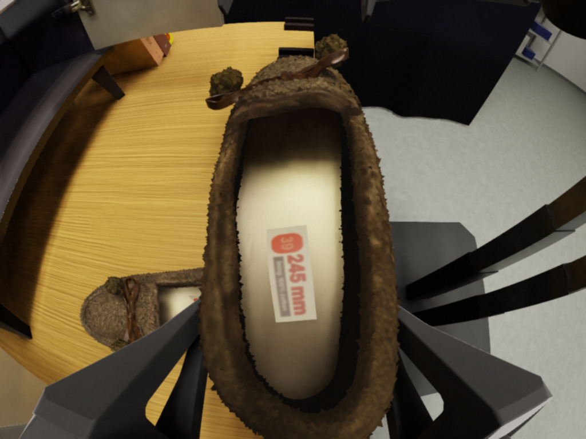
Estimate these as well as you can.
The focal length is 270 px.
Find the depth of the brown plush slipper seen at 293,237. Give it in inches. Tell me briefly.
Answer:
Depth: 4.8 inches.
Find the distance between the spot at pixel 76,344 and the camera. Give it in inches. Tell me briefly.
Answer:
Estimated at 9.6 inches.
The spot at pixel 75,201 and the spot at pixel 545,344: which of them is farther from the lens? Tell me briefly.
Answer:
Probably the spot at pixel 545,344.
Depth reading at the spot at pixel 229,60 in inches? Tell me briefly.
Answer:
Approximately 19.0 inches.
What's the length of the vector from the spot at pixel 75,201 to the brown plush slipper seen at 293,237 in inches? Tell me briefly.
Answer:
I get 16.5 inches.
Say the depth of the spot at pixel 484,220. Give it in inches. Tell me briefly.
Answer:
Roughly 46.1 inches from the viewpoint.
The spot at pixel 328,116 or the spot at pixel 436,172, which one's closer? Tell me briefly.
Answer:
Should be the spot at pixel 328,116.
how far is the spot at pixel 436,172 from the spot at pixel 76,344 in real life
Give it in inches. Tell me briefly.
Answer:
Straight line: 61.5 inches.
